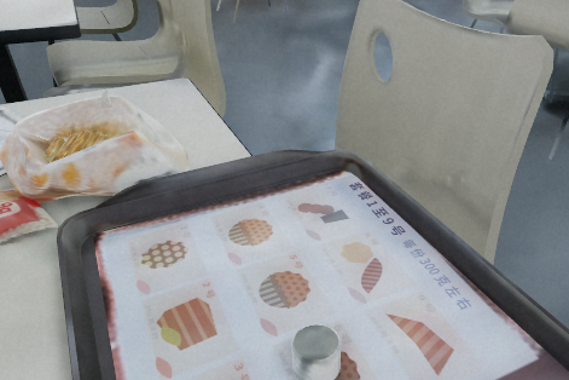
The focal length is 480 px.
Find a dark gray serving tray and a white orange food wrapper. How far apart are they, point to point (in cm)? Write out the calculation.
Dark gray serving tray: at (272, 166), depth ≈ 48.6 cm
White orange food wrapper: at (152, 157), depth ≈ 45.7 cm
Gap across the image ≈ 11.0 cm
Depth gap = 48.6 - 45.7 = 2.9 cm
Distance = √(gap across the image² + depth gap²) = √(11.0² + 2.9²) = 11.4 cm
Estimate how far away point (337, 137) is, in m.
0.844
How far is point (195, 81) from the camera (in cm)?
151.2
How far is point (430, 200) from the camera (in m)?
0.701
